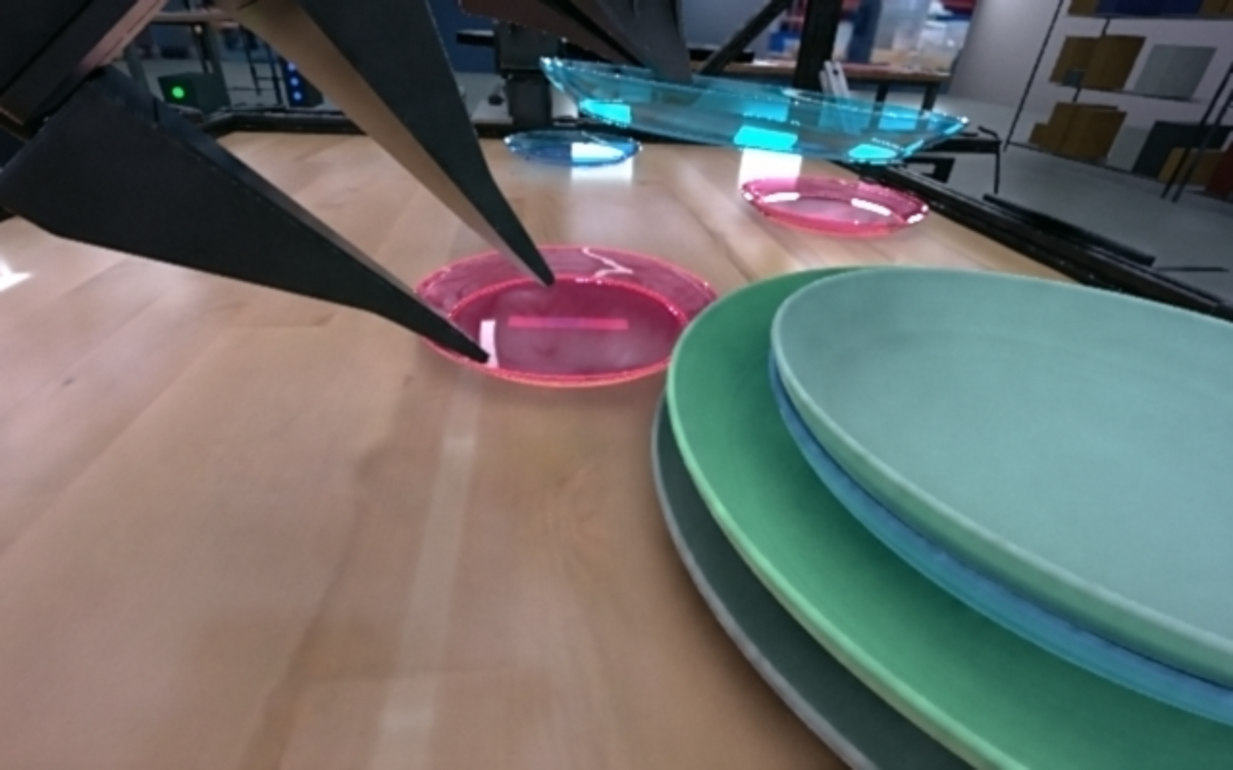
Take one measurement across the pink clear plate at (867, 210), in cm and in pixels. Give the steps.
True size ≈ 15.2 cm
Edge pixels: (743, 196), (926, 216)
Size in the image = √((926 − 743)² + (216 − 196)²) = 184 px
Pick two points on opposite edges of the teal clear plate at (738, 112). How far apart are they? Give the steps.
True size ≈ 12.0 cm
Edge pixels: (560, 89), (937, 143)
Size in the image = √((937 − 560)² + (143 − 89)²) = 381 px
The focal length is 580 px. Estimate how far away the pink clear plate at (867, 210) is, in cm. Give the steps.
Depth = focal length × true size / size in the image = 580 × 15.2 / 184 = 47.9 cm
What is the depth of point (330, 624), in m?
0.150
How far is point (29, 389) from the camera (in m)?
0.231
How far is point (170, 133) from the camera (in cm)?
8.6
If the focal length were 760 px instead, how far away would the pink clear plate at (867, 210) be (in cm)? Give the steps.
Depth = focal length × true size / size in the image = 760 × 15.2 / 184 = 62.8 cm
